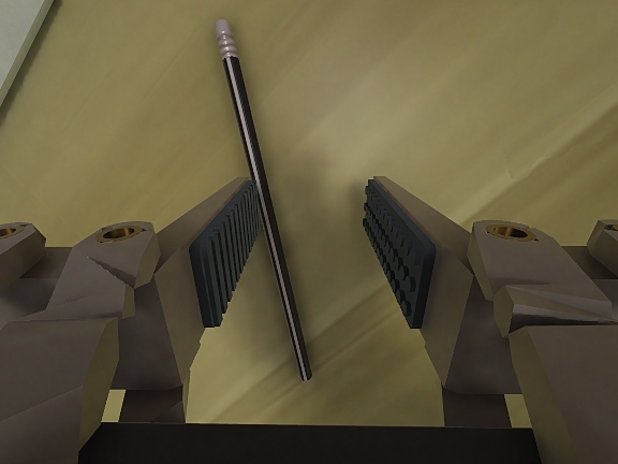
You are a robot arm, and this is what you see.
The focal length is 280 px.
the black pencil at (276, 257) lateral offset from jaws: Left by 17 mm.
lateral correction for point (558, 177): Right.
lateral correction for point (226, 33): Left.
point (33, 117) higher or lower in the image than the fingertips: Higher.
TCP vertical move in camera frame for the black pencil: Down.
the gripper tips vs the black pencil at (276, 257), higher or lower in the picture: Higher.
